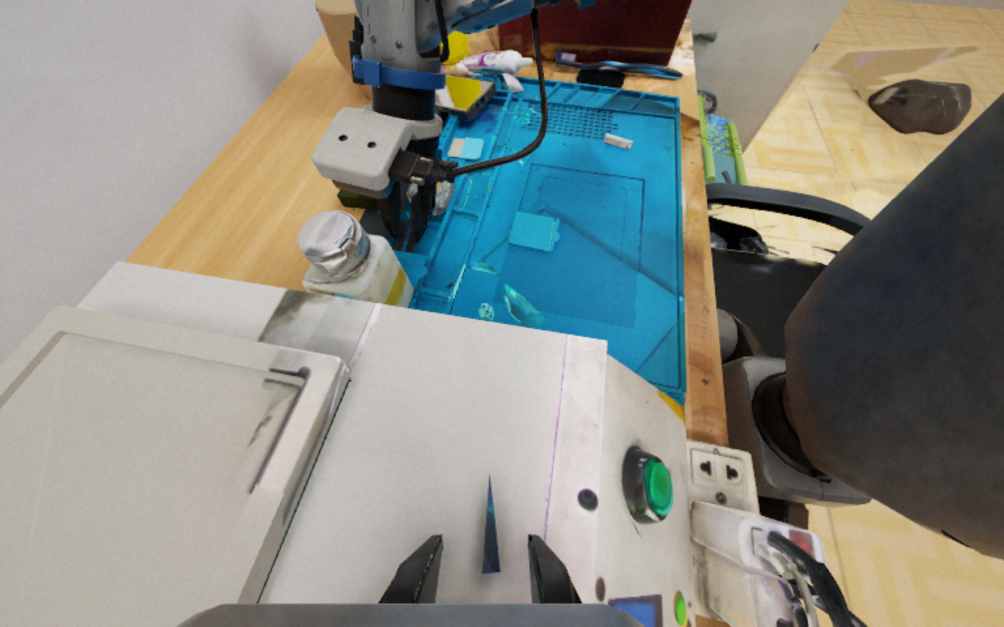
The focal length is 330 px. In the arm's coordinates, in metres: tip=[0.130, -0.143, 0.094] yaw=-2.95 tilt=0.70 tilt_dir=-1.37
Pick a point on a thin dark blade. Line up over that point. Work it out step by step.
Thin dark blade: at (492, 550)
Where the gripper would land: (487, 532)
Error right in the image ≈ 0.002 m
Error up in the image ≈ -0.005 m
Image right, in the arm's axes = (cos(yaw), sin(yaw)) = (cos(-2.95), sin(-2.95)) = (-0.982, -0.190)
Image up, in the arm's axes = (-sin(yaw), cos(yaw)) = (0.190, -0.982)
Move = error right * image right + error up * image up = 0.002 * (-0.982, -0.190) + (-0.005) * (0.190, -0.982) = (-0.003, 0.005) m
Target = tip + move = (0.130, -0.143) + (-0.003, 0.005) = (0.127, -0.138) m
Distance to move = sqrt((-0.003)^2 + 0.005^2) = 0.006 m
Lined up before moving (within 0.02 m)? 0.006 < 0.02, so yes
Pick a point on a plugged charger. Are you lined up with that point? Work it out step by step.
Plugged charger: at (743, 601)
Where the gripper would land: (487, 532)
Error right in the image ≈ 0.128 m
Error up in the image ≈ -0.036 m
Image right, in the arm's axes = (cos(yaw), sin(yaw)) = (cos(-2.95), sin(-2.95)) = (-0.982, -0.190)
Image up, in the arm's axes = (-sin(yaw), cos(yaw)) = (0.190, -0.982)
Move = error right * image right + error up * image up = 0.128 * (-0.982, -0.190) + (-0.036) * (0.190, -0.982) = (-0.133, 0.011) m
Target = tip + move = (0.130, -0.143) + (-0.133, 0.011) = (-0.003, -0.132) m
Distance to move = sqrt((-0.133)^2 + 0.011^2) = 0.133 m
Lined up (within 0.02 m)? 0.133 >= 0.02, so no
